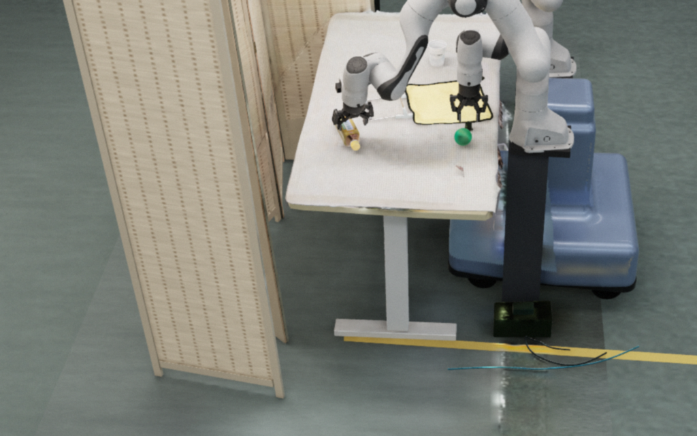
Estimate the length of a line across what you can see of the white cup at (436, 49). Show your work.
True size ≈ 10.3 cm
Edge pixels: (436, 40), (436, 66)
Size in the image = 66 - 40 = 26 px
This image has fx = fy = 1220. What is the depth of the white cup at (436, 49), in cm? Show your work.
Depth = focal length × true size / size in the image = 1220 × 10.3 / 26 = 483.3 cm
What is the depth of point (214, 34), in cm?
352.2
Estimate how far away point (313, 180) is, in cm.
417.6
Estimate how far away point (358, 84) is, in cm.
408.3
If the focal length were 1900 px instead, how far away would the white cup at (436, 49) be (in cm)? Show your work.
Depth = focal length × true size / size in the image = 1900 × 10.3 / 26 = 752.7 cm
